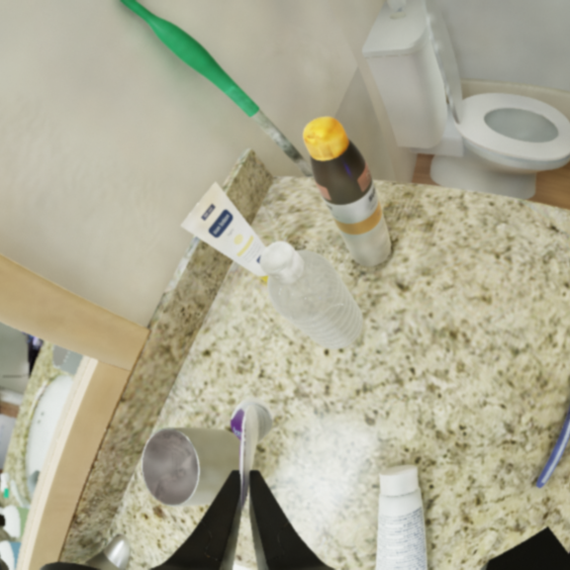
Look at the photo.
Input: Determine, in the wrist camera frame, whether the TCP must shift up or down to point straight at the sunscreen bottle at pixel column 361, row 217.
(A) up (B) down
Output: A
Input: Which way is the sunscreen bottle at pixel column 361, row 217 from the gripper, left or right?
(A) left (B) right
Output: B
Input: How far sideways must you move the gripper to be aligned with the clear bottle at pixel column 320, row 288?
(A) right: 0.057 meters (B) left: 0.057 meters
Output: A
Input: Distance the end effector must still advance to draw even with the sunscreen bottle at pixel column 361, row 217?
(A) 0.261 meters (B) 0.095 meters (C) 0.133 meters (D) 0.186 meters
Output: D
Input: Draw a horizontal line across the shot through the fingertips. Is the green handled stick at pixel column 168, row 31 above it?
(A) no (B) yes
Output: B
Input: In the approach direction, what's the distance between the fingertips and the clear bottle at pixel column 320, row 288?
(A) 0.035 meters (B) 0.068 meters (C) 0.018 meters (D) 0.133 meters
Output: D
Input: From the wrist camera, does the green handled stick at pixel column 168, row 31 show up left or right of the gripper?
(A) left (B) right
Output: A
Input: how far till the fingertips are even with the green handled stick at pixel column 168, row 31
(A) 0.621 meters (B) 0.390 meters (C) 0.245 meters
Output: C
